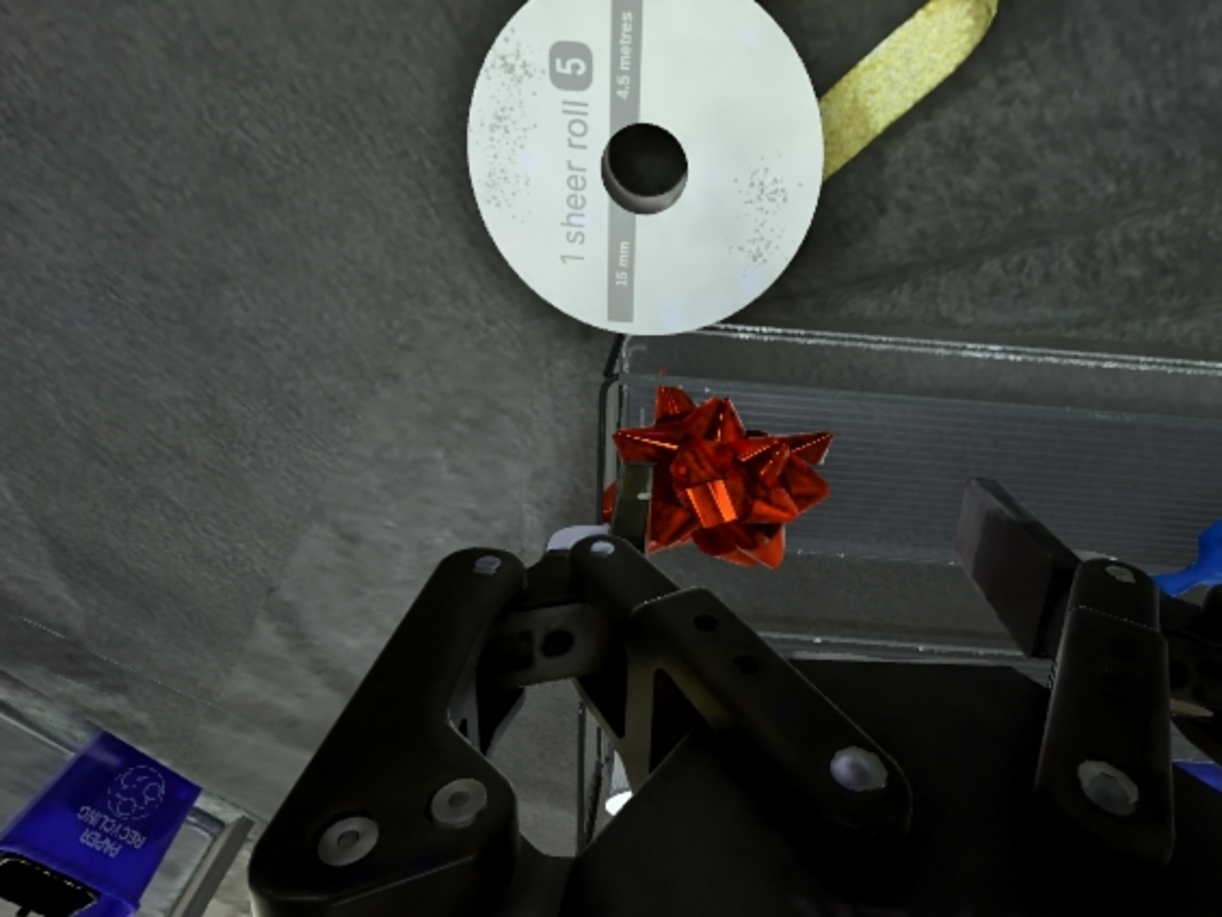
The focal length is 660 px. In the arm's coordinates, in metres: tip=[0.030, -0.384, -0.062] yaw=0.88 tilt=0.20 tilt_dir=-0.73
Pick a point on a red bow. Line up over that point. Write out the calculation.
Red bow: pixel (764, 489)
Going straight down, the gripper lands at: (792, 446)
Error right in the picture ≈ -0.008 m
Error up in the picture ≈ -0.008 m
Picture right, in the arm's axes = (cos(yaw), sin(yaw)) = (cos(0.88), sin(0.88)) = (0.637, 0.771)
Picture up, in the arm's axes = (-sin(yaw), cos(yaw)) = (-0.771, 0.637)
Move = error right × picture right + error up × picture up = -0.008 × (0.637, 0.771) + (-0.008) × (-0.771, 0.637) = (0.001, -0.011) m
Goal = tip + move = (0.030, -0.384) + (0.001, -0.011) = (0.031, -0.395) m
Distance to move = √(0.001² + (-0.011)²) = 0.011 m
Lined up before moving (within 0.02 m)? 0.011 < 0.02, so yes
